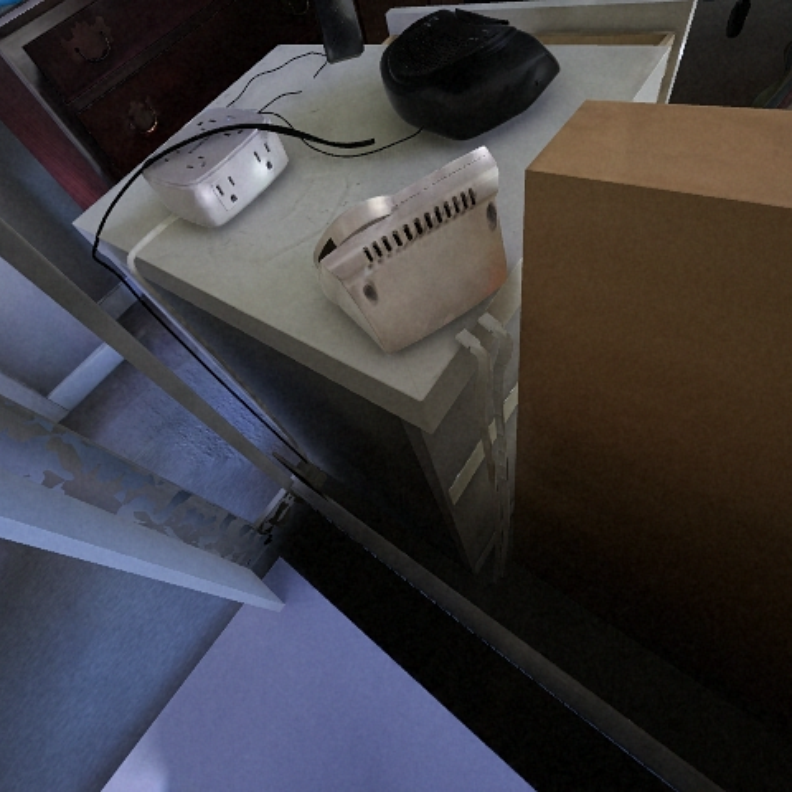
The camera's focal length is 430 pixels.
What's the minimum gripper opening that fits around the alarm clock at column 457, row 254? No need to be exact. 4 inches
Can you tell how far the alarm clock at column 457, row 254 is from the camera? No need to be exact. 9 inches
Is the dresser drawer at column 114, row 40 farther from the camera than the white power strip at column 198, row 190, or is it the other way around? the dresser drawer
